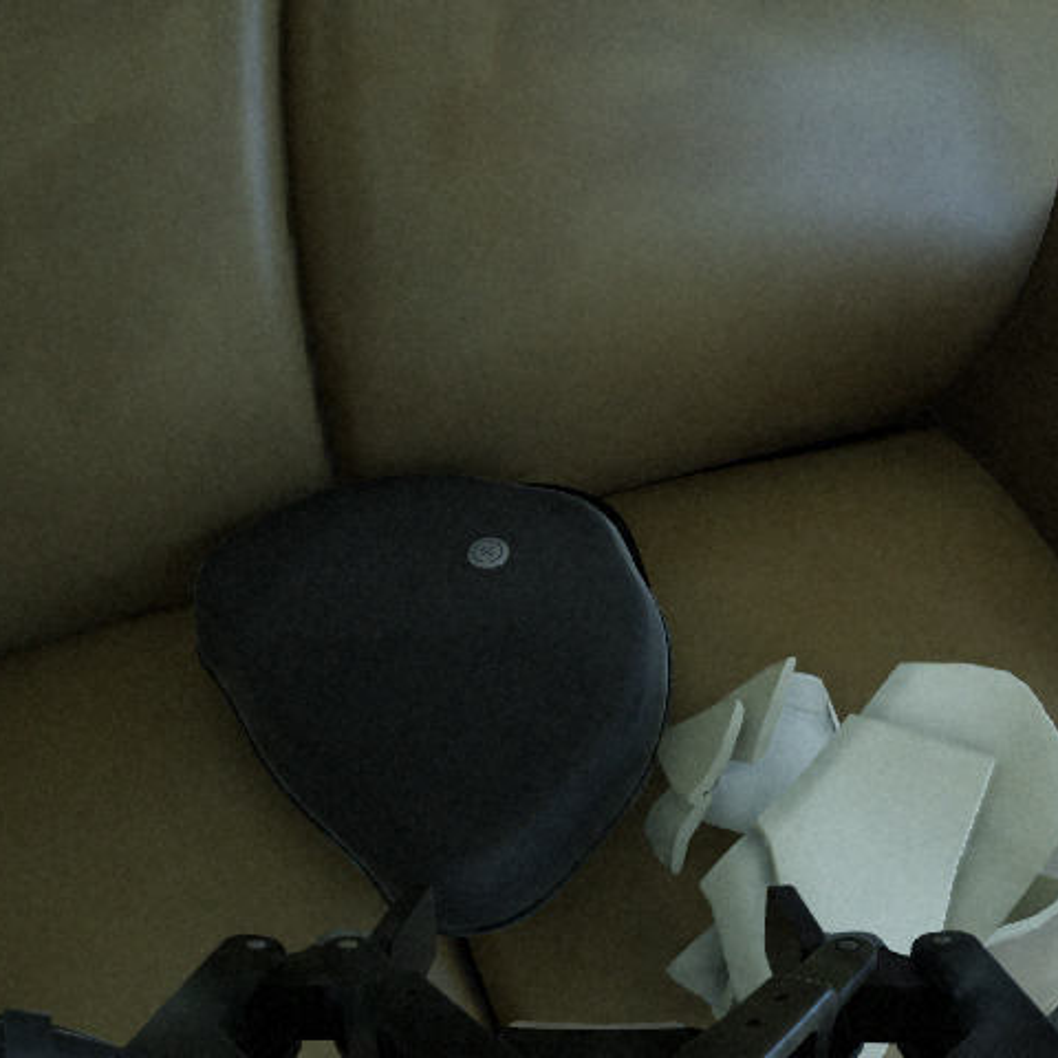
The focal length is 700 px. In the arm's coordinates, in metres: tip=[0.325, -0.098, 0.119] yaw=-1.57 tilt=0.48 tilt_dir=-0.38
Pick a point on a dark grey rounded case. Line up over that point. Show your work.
Dark grey rounded case: at (461, 702)
Going straight down, the gripper lands at: (534, 915)
Offset right in the picture ≈ -0.043 m
Offset up in the picture ≈ 0.087 m
Picture right, in the arm's axes = (cos(yaw), sin(yaw)) = (cos(-1.57), sin(-1.57)) = (0.001, -1.000)
Picture up, in the arm's axes = (-sin(yaw), cos(yaw)) = (1.000, 0.001)
Move = offset right × picture right + offset up × picture up = -0.043 × (0.001, -1.000) + 0.087 × (1.000, 0.001) = (0.087, 0.043) m
Goal = tip + move = (0.325, -0.098) + (0.087, 0.043) = (0.412, -0.055) m
Distance to move = √(0.087² + 0.043²) = 0.097 m
Lined up already (within 0.02 m)? 0.097 ≥ 0.02, so no
